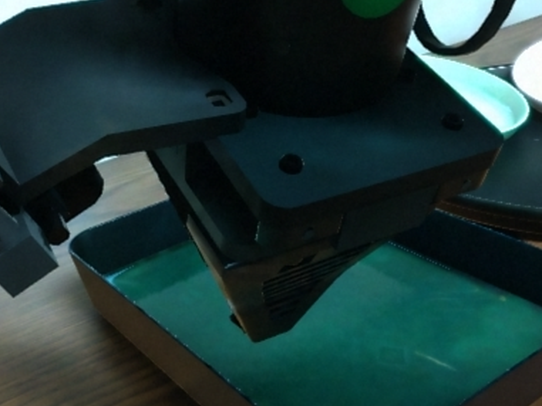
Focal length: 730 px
Question: The spot at pixel x=453, y=352 — depth (inches)? Leave out the unit.
Answer: 14.3

Question: How far does the camera sit from the spot at pixel x=420, y=393 (inches)? Leave out the unit.
Answer: 13.3

Question: Based on this photo, what's the distance between the spot at pixel x=51, y=97 and the spot at pixel x=445, y=259 (inches)? Leave out the unit.
Answer: 12.7

Question: whether the spot at pixel x=302, y=220 is farther from the viewer than the spot at pixel x=91, y=278
Yes or no?
Answer: No.

Question: need distance the spot at pixel x=302, y=220 to the spot at pixel x=285, y=22
(Unit: inches) Leave out the unit.
Answer: 1.6

Question: Please determine how far apart the spot at pixel x=91, y=278 and the spot at pixel x=420, y=393 are. (Unit: inches) Leave out the unit.
Answer: 7.8

Question: Camera-to-spot at pixel x=51, y=97 range (inches)? Leave out the unit.
Answer: 6.2

